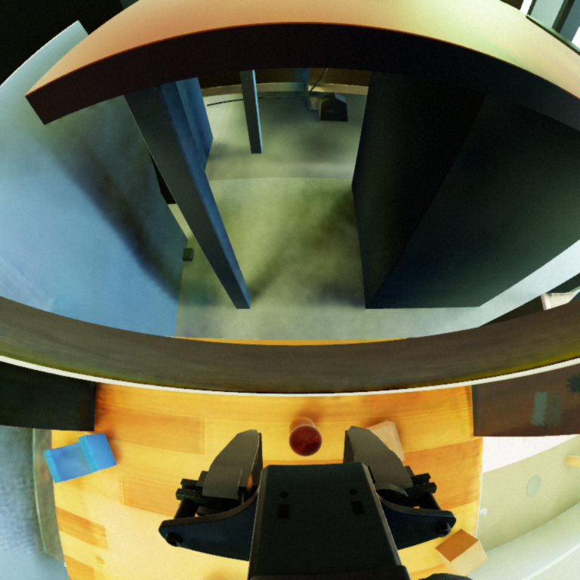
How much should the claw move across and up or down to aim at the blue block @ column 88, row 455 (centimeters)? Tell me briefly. 16 centimetres to the left and 5 centimetres down.
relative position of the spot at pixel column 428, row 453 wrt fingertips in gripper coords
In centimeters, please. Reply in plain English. 10 centimetres to the right, 6 centimetres down and 5 centimetres forward in the gripper frame.
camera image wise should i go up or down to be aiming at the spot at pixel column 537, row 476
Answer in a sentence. Camera frame says down.
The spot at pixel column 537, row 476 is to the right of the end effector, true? yes
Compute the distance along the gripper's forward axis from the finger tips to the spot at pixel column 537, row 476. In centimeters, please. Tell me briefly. Still 9 centimetres.
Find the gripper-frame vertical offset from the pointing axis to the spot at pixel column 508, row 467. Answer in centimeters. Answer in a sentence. For the arm to point straight at the spot at pixel column 508, row 467, its up/down shift in the gripper's frame is 16 centimetres down.
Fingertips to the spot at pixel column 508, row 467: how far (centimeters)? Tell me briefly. Roughly 33 centimetres.
